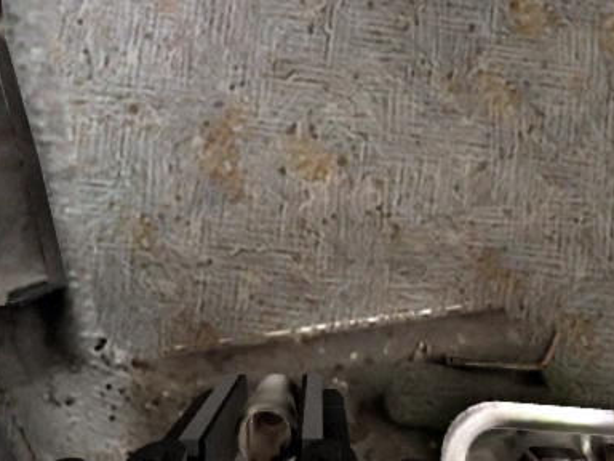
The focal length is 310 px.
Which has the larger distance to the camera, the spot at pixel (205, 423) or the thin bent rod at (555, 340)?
I'd go with the thin bent rod at (555, 340).
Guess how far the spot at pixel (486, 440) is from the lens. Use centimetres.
Looks like 19.6 cm.
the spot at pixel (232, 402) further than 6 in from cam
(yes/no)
No.
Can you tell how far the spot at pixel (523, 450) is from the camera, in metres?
Approximately 0.194 m.
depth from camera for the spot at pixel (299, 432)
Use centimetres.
Depth: 7.6 cm.
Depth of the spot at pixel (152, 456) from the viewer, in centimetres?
Approximately 6.7 cm.
